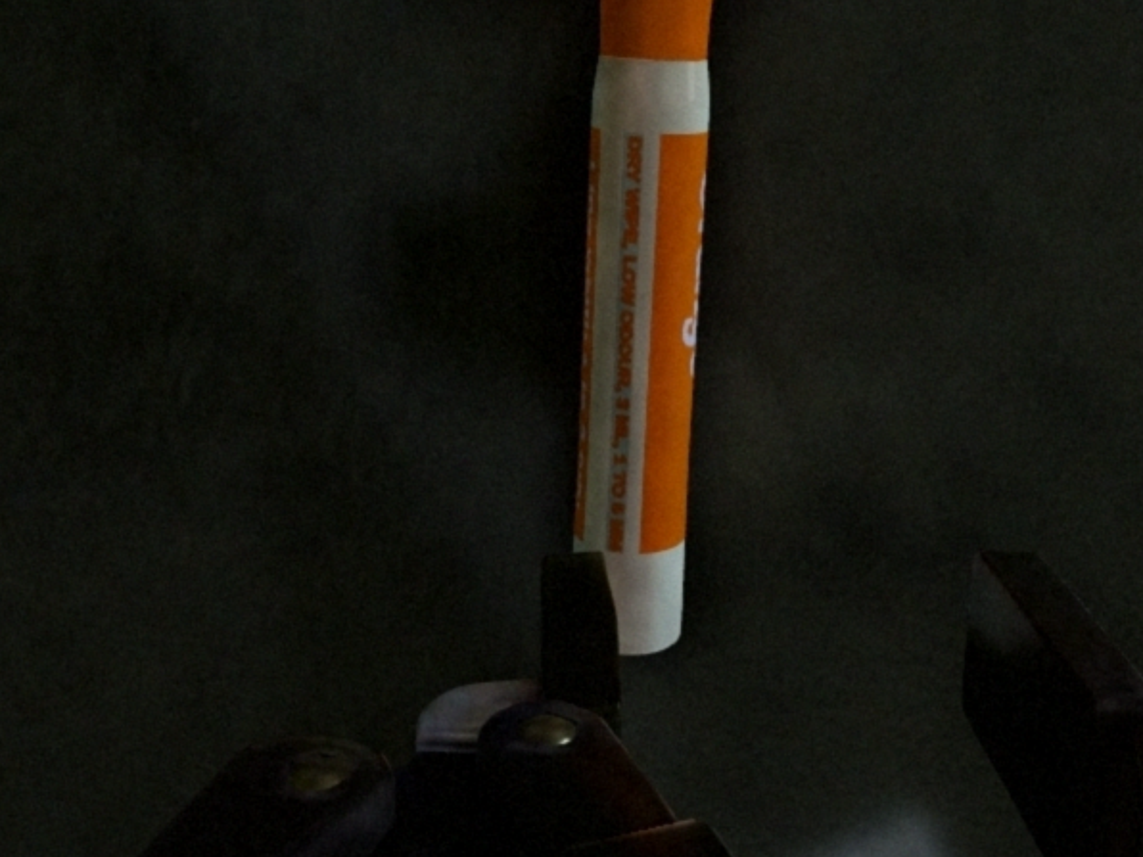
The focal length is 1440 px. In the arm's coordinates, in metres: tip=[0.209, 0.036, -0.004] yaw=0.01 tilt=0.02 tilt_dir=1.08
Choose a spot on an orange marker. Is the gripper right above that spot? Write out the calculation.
Orange marker: at (647, 315)
Where the gripper would land: (709, 440)
Offset right in the image ≈ -0.012 m
Offset up in the image ≈ 0.025 m
Image right, in the arm's axes = (cos(yaw), sin(yaw)) = (cos(0.01), sin(0.01)) = (1.000, 0.010)
Image up, in the arm's axes = (-sin(yaw), cos(yaw)) = (-0.010, 1.000)
Move = offset right · image right + offset up · image up = -0.012 · (1.000, 0.010) + 0.025 · (-0.010, 1.000) = (-0.012, 0.025) m
Goal = tip + move = (0.209, 0.036) + (-0.012, 0.025) = (0.197, 0.061) m
Length of the move = √((-0.012)² + 0.025²) = 0.028 m
Lined up (within 0.02 m)? 0.028 ≥ 0.02, so no
